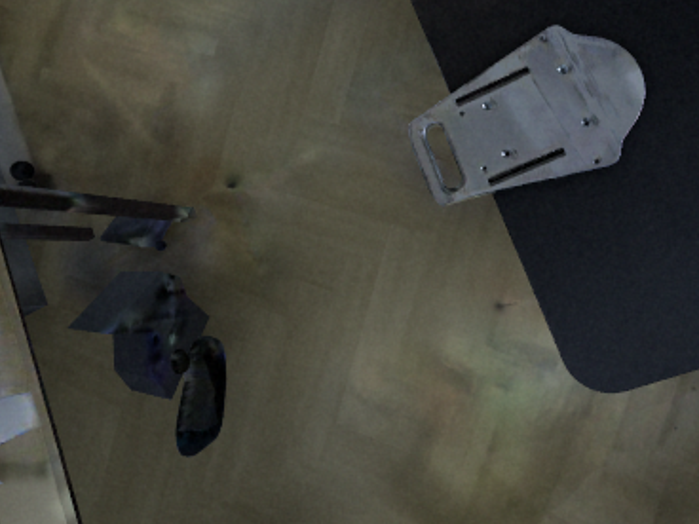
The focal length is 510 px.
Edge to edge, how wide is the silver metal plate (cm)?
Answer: Around 16.9 cm.
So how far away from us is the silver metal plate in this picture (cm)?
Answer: Around 62.0 cm.
